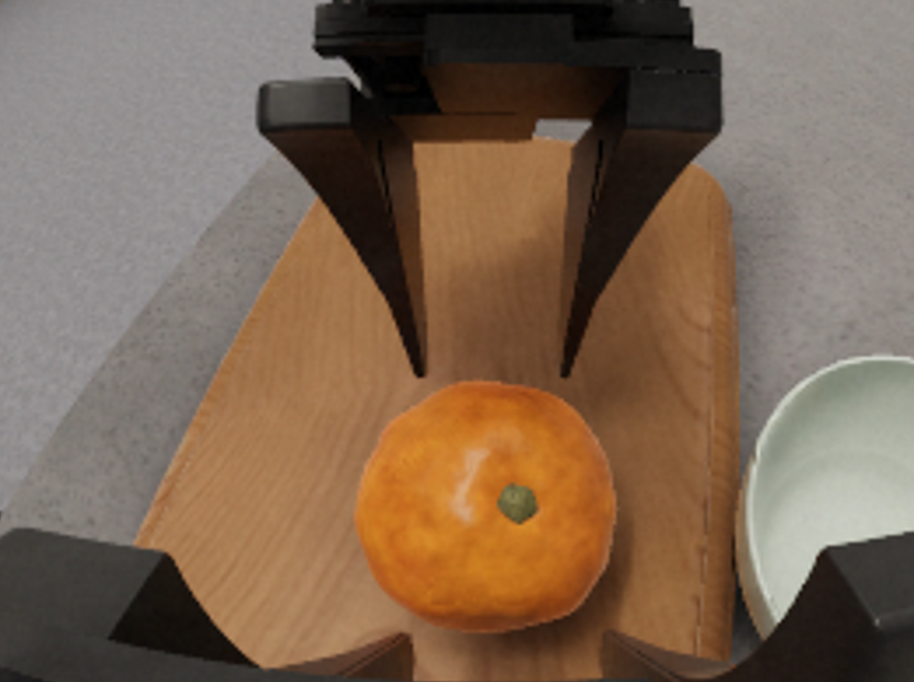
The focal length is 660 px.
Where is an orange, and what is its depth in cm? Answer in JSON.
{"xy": [523, 487], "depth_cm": 15.1}
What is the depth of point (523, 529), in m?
0.147
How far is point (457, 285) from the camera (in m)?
0.292
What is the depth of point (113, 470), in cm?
23.9
